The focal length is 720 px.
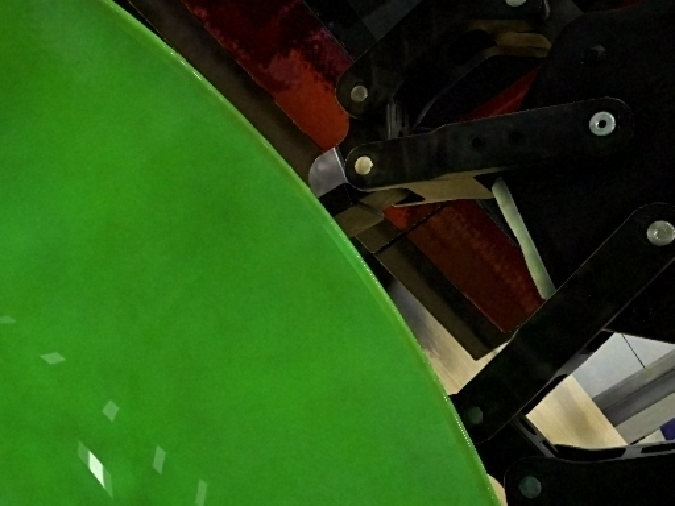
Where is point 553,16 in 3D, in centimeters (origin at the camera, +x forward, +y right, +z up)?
(17.4, 5.2, 5.7)

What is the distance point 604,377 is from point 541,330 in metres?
0.797

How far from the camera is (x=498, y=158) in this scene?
6.40 inches

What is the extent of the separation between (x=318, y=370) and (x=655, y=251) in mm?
75

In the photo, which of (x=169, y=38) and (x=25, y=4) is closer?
(x=25, y=4)

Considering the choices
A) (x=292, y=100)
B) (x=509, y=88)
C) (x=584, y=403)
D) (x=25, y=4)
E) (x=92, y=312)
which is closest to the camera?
(x=25, y=4)

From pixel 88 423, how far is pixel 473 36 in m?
0.136

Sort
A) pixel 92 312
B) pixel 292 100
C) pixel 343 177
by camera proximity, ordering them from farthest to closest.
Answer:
pixel 292 100 → pixel 343 177 → pixel 92 312

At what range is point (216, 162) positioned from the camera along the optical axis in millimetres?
151

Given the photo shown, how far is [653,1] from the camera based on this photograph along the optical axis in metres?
0.158

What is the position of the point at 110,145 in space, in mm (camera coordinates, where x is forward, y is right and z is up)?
(141, -44, 21)

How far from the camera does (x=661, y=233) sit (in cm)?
14.6

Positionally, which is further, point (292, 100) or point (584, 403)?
point (584, 403)

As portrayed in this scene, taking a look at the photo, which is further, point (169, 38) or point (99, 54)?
point (169, 38)

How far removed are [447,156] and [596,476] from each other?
0.077m

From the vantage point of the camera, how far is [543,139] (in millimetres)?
159

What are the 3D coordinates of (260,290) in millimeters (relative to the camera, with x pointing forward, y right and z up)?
(159, -17, -8)

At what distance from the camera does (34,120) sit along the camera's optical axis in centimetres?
13.0

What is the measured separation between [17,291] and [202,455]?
5.1 centimetres

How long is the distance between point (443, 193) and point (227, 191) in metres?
0.062

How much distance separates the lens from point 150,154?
14.5cm

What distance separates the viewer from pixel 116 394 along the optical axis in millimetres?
154

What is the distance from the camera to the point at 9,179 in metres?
0.133
